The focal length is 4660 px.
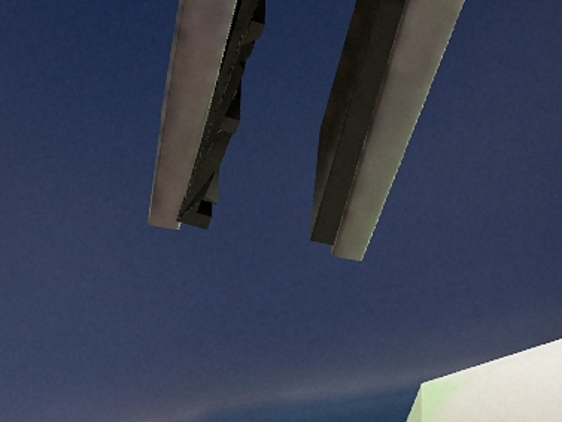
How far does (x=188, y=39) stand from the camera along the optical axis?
0.55 meters

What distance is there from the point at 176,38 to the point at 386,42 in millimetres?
25

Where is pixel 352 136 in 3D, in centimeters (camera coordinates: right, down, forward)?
(0.9, -0.9, 56.2)

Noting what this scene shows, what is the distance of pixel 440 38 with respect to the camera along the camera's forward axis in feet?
1.79

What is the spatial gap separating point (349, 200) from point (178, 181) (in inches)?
0.83

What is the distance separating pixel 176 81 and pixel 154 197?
2.2cm

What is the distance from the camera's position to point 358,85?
21.83 inches

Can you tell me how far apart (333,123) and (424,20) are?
0.03 meters

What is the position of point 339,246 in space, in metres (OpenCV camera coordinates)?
(0.007, 0.004, 0.577)

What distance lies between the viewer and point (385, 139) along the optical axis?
1.840 ft

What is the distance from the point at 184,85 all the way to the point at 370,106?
2.2cm

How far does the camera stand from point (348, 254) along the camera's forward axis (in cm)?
57.8

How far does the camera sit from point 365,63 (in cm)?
55.1

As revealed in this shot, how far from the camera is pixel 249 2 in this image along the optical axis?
545 millimetres

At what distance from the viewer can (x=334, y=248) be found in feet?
1.89

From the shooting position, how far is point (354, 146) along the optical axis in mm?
563

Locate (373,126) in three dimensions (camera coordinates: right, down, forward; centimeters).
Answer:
(1.1, -1.0, 55.9)
